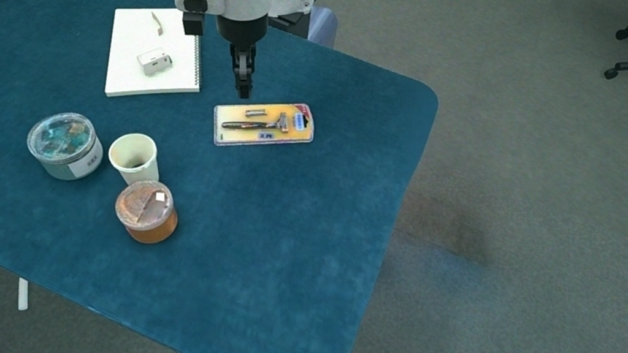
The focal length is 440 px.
<question>Of the two, the brown round jar @ (168, 227) and the surface at (289, 1), which is closest to the camera?</question>
<answer>The brown round jar @ (168, 227)</answer>
<question>Pick the farther one: the small white box @ (157, 63) or the white paper cup @ (129, 160).</question>
<answer>The small white box</answer>
<question>Can you see whether the surface at (222, 33) or the surface at (146, 51) is farther from the camera?</question>
<answer>The surface at (146, 51)</answer>
<question>The surface at (297, 18) farther than the yellow razor package @ (286, 130) by?</question>
<answer>19.6 cm</answer>
